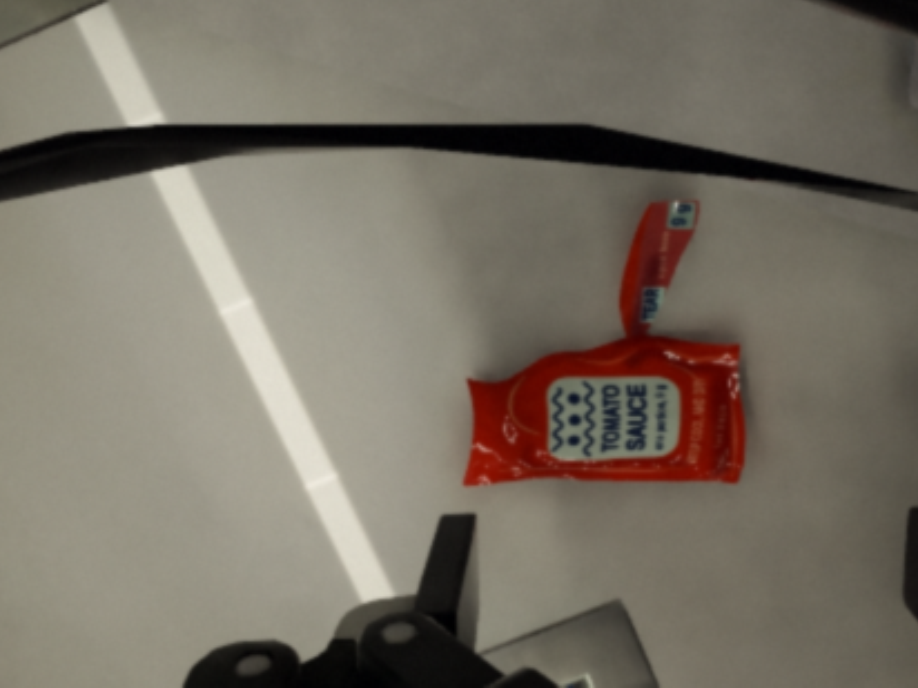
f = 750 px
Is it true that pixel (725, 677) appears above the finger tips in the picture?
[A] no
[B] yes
[A]
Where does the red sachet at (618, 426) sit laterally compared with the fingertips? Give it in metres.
0.011 m left
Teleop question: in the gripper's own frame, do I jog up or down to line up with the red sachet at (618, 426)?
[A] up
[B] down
[A]
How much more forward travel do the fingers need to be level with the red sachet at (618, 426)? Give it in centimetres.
1.9 cm
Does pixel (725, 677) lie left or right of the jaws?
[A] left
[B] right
[B]
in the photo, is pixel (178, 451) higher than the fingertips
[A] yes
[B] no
[A]
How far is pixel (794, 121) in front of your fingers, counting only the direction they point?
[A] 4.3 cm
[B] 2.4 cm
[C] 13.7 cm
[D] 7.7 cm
[B]
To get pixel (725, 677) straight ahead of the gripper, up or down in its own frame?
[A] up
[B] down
[B]
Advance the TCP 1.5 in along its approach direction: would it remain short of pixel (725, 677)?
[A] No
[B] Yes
[A]
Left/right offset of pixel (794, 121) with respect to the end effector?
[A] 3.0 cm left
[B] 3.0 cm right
[B]
